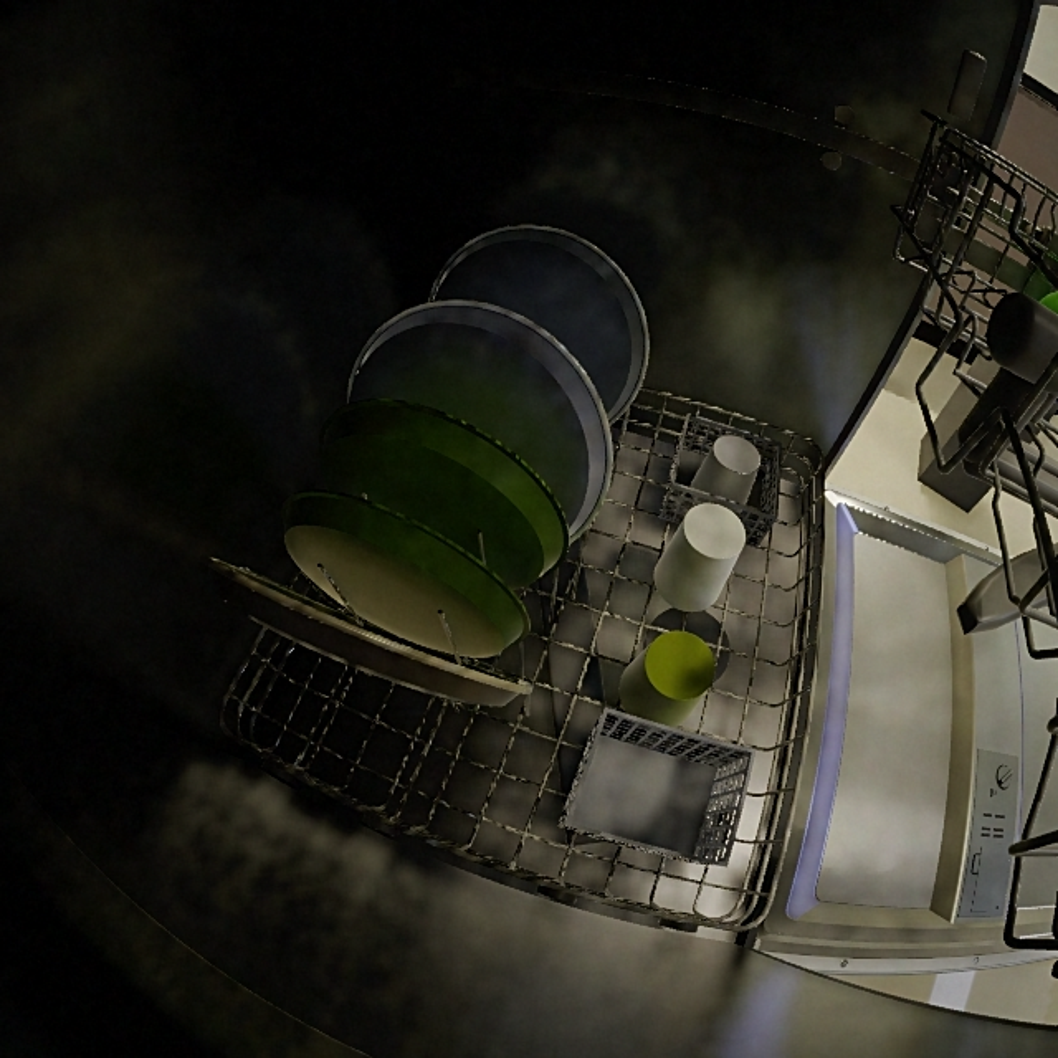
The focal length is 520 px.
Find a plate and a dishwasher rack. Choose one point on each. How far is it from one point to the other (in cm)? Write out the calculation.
Plate: at (374, 569), depth ~ 29.4 cm
Dishwasher rack: at (552, 886), depth ~ 30.0 cm
Gap in the image plane ~ 24.7 cm
Depth gap = 30.0 - 29.4 = 0.6 cm
Distance = sqrt(gap in the image plane**2 + depth gap**2) = sqrt(24.7**2 + 0.6**2) = 24.7 cm
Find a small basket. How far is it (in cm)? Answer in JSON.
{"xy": [680, 476], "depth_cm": 58.0}
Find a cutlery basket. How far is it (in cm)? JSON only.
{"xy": [619, 774], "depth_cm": 40.3}
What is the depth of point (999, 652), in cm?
45.7
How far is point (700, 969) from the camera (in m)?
0.20
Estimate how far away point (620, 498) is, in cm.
60.6
